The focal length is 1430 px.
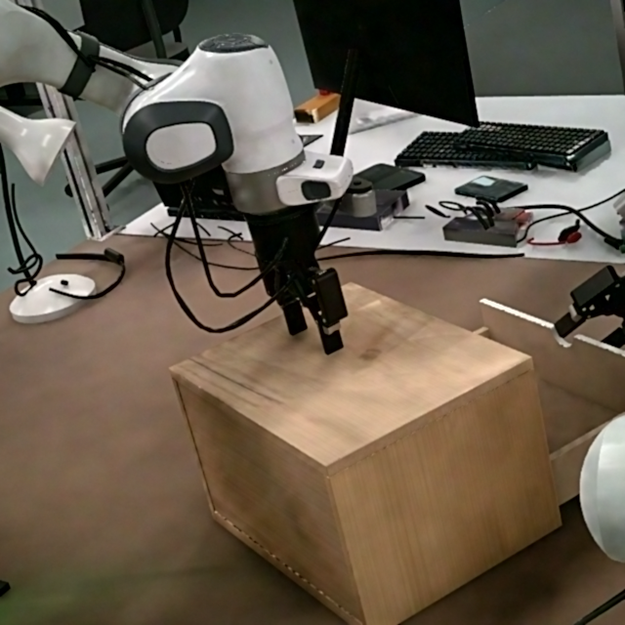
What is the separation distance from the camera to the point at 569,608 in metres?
1.42

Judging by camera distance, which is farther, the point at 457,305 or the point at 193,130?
the point at 457,305

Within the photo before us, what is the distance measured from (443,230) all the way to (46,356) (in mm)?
674

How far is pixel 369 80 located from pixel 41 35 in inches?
47.78

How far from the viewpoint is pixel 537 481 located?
1512 millimetres

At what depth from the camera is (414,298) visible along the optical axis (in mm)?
2167

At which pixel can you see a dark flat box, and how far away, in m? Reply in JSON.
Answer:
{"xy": [503, 191], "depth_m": 2.463}

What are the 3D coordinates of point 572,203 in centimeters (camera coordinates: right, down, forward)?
(43.1, -18.0, 237.4)

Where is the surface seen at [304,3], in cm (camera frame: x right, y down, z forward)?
(-1.6, -58.8, 272.6)

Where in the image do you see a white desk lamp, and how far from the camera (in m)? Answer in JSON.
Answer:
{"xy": [27, 308], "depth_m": 2.425}

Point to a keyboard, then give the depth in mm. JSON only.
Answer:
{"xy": [437, 146], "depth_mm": 2725}

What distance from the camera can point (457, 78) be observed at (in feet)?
7.86

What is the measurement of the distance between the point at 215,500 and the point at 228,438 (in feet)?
0.50

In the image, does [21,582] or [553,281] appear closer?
[21,582]

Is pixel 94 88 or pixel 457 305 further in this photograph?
pixel 457 305

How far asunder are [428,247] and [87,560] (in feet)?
2.90

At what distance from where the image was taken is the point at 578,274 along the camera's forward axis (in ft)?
6.93

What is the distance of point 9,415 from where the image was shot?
2114 millimetres

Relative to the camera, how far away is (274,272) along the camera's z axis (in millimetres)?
1631

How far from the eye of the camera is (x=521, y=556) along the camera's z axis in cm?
151.4
